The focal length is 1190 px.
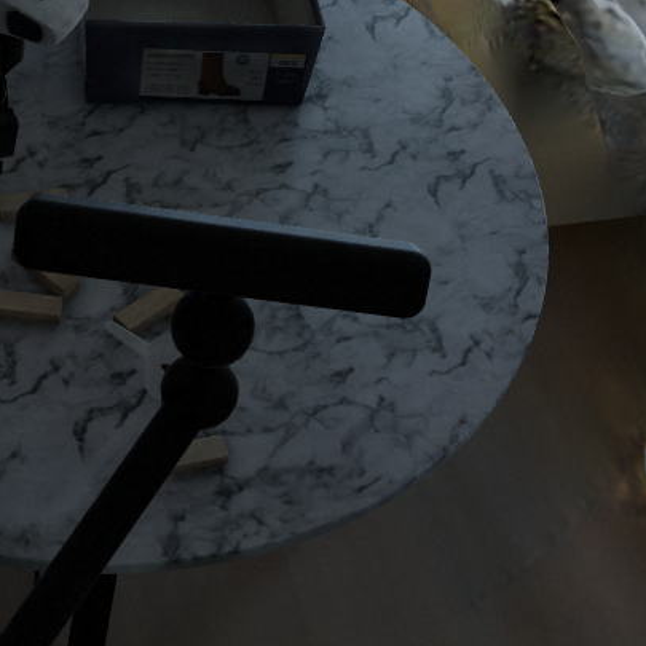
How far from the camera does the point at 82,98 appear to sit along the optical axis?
1.395 meters

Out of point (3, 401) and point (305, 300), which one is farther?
point (3, 401)

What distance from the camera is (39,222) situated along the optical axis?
0.480 meters

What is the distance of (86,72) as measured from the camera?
4.436 feet

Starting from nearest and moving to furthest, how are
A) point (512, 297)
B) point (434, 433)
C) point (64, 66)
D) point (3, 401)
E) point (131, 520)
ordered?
point (131, 520) → point (3, 401) → point (434, 433) → point (512, 297) → point (64, 66)

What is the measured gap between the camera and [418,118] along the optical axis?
4.887 ft

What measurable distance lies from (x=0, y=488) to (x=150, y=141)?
485mm

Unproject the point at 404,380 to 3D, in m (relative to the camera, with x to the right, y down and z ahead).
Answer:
(0.083, 0.059, 1.226)

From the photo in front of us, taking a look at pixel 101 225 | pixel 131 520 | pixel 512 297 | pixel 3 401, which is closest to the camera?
pixel 101 225

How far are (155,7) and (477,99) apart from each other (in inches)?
16.81

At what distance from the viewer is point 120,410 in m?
1.134

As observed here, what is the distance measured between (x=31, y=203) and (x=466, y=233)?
942 millimetres

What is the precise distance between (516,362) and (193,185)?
0.407 m

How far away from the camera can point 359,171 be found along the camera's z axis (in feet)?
4.622

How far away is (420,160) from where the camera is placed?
4.731 ft

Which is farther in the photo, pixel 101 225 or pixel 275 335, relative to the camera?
pixel 275 335

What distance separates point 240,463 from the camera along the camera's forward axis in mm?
1124

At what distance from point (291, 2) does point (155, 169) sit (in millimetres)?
311

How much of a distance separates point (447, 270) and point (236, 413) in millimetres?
320

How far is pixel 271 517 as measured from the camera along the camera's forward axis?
1.094 metres

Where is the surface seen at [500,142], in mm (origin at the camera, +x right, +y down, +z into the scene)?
(219, -223, 1491)

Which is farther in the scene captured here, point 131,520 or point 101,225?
point 131,520

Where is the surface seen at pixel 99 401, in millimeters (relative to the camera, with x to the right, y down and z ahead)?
(-214, 75, 1136)
